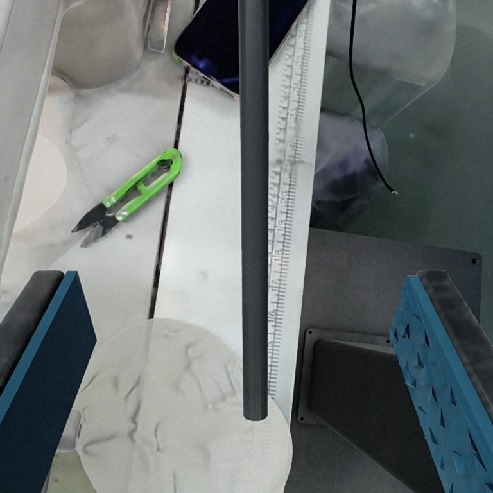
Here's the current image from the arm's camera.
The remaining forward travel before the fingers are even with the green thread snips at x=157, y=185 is 25 centimetres.
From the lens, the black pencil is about 11 centimetres away.
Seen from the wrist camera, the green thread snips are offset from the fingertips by 7 centimetres left.
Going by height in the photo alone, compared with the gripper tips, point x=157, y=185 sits higher.
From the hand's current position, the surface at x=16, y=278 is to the left.
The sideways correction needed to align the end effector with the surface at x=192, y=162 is 4 centimetres left.
